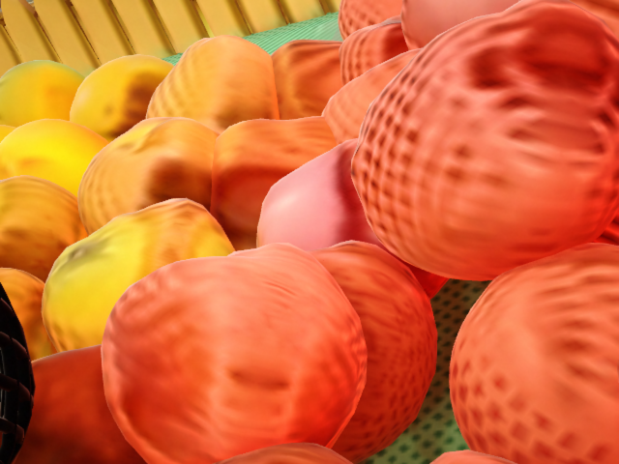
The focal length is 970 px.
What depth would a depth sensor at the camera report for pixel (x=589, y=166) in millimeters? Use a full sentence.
The z-distance from the camera to pixel (x=589, y=166) is 309 millimetres.
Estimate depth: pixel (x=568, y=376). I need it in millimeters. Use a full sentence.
Seen from the camera, pixel (x=568, y=376) lies at a depth of 299 millimetres.
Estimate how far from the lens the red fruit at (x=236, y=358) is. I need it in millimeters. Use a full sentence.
The distance between the camera and the red fruit at (x=236, y=358) comes out to 290 millimetres.
